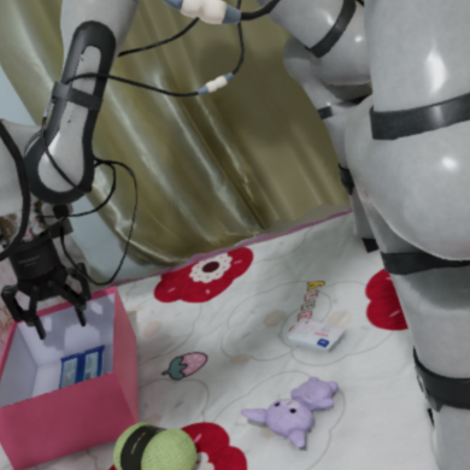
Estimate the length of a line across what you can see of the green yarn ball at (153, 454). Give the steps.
Real span ~ 11.2 cm
Edges: (114, 447), (194, 463)
Span in pixels = sqrt((194 - 114)**2 + (463 - 447)**2) = 82 px
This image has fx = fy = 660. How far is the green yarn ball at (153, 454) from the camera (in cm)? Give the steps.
Distance from the camera = focal length * real span / span in pixels = 660 * 11.2 / 82 = 90.1 cm
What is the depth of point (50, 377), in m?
1.20
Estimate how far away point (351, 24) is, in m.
1.01
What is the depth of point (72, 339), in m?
1.23
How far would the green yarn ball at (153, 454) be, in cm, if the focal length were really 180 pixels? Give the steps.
Distance from the camera = focal length * real span / span in pixels = 180 * 11.2 / 82 = 24.6 cm
